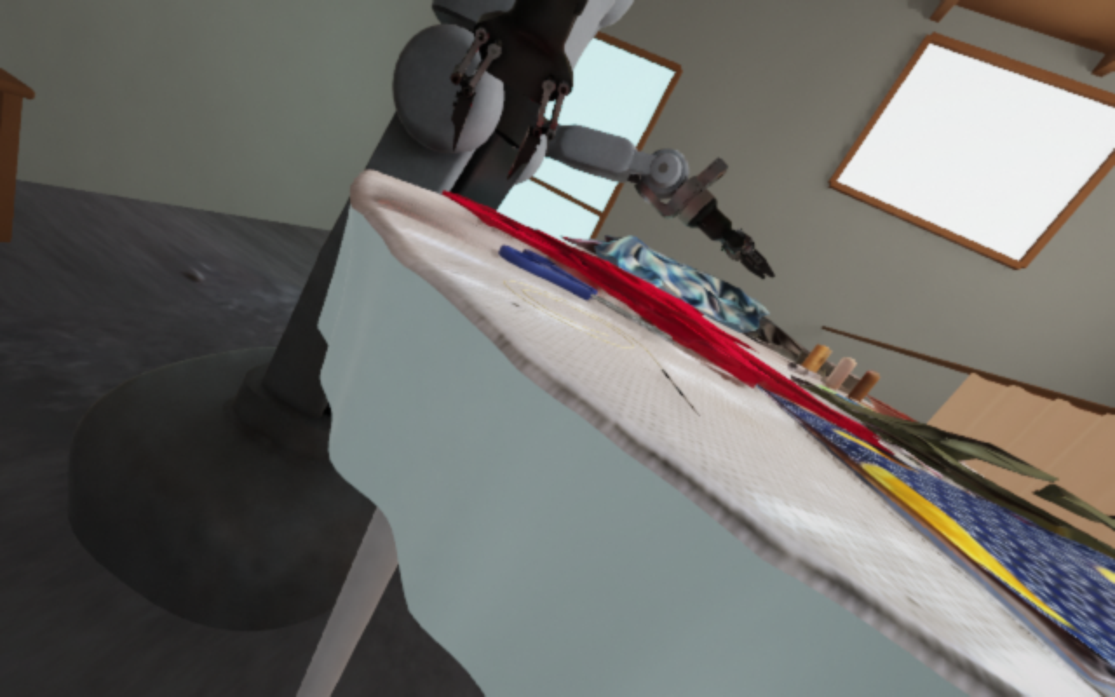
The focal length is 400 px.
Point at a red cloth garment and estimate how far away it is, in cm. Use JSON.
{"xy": [744, 366], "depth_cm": 27.2}
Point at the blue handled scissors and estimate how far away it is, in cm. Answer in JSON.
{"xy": [556, 274], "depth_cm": 24.5}
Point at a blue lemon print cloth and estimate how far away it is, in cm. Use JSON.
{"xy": [988, 537], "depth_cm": 16.5}
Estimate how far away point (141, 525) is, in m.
0.56
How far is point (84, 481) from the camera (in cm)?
57.7
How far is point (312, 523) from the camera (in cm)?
61.4
